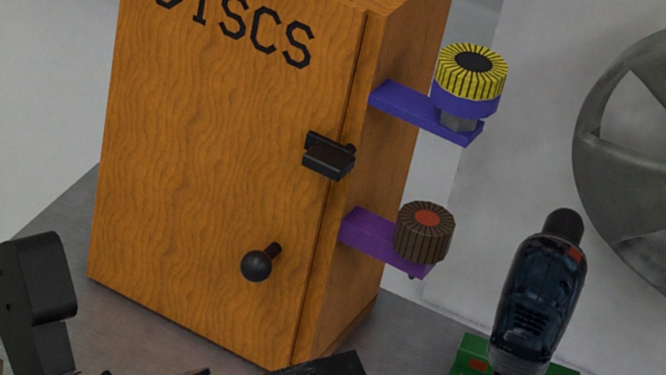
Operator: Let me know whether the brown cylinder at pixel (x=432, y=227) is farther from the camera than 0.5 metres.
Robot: yes
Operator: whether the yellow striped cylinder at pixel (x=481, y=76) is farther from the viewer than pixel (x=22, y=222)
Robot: no
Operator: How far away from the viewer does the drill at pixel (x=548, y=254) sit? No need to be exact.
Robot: 1.2 metres
